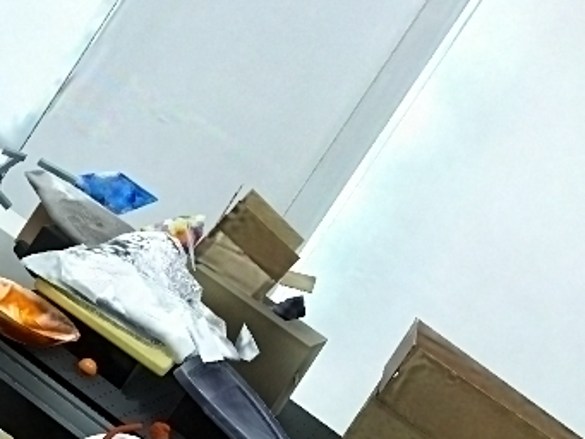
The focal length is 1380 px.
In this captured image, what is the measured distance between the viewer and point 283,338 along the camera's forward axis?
2607mm

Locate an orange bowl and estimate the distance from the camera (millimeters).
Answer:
(21,306), 2330 millimeters

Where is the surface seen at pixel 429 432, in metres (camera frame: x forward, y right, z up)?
(2.520, 0.249, -0.386)

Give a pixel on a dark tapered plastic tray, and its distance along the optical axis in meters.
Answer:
[213,390], 2.362 meters

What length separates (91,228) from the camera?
262.7 centimetres

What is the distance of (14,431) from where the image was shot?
103.65 inches

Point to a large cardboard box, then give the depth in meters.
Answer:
[467, 436], 2.507 meters

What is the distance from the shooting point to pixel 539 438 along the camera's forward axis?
2.481 metres

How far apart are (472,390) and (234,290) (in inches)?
19.27

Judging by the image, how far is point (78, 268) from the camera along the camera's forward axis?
2.327 metres

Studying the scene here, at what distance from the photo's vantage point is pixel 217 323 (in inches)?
99.88

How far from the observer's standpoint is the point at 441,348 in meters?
2.948

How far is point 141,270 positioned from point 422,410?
572mm

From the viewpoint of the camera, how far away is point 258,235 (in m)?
2.657

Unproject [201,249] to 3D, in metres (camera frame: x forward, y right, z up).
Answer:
(2.680, -0.176, -0.058)

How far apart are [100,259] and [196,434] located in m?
0.336
